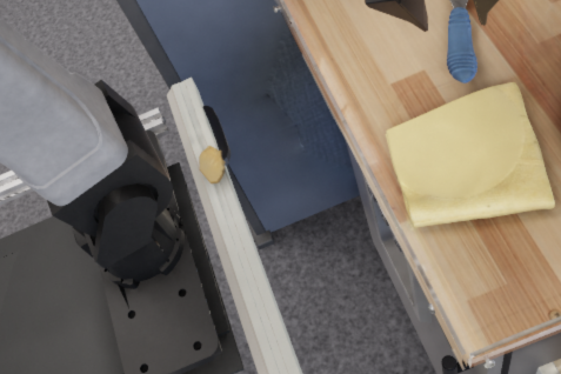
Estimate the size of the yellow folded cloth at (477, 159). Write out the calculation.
Real size ≈ 10.5 cm
Endpoints: (397, 182), (538, 142)
Size in pixels = √((538 - 397)² + (182 - 142)²) = 147 px
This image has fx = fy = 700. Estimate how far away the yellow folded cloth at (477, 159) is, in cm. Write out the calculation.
Depth = focal length · real size / size in pixels = 700 · 10.5 / 147 = 50.0 cm
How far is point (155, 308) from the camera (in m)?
0.500
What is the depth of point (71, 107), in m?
0.370
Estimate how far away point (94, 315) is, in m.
0.536
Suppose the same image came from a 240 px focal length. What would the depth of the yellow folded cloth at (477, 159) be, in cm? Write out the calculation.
Depth = focal length · real size / size in pixels = 240 · 10.5 / 147 = 17.1 cm
